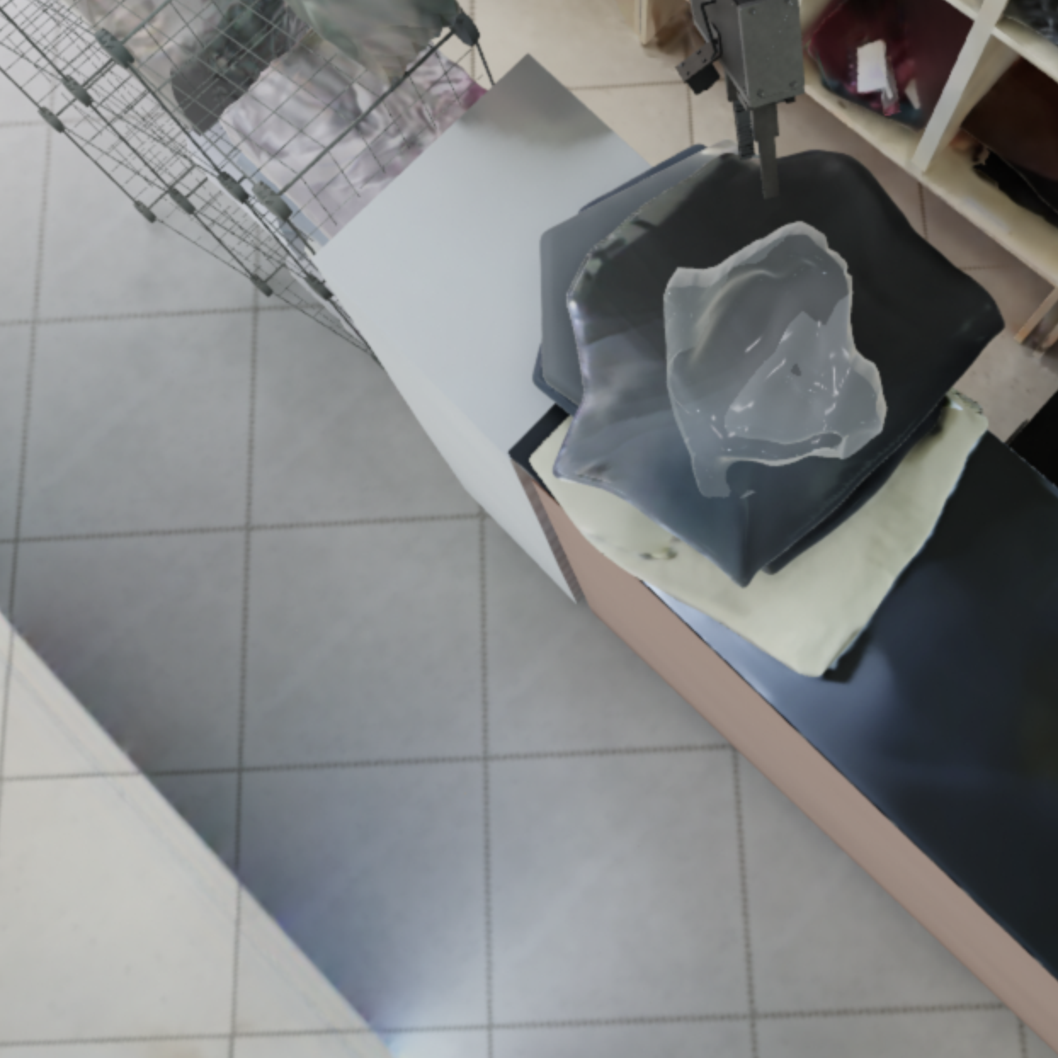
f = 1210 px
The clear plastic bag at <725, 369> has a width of 6.4 inches.
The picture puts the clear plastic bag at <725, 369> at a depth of 40.6 inches.
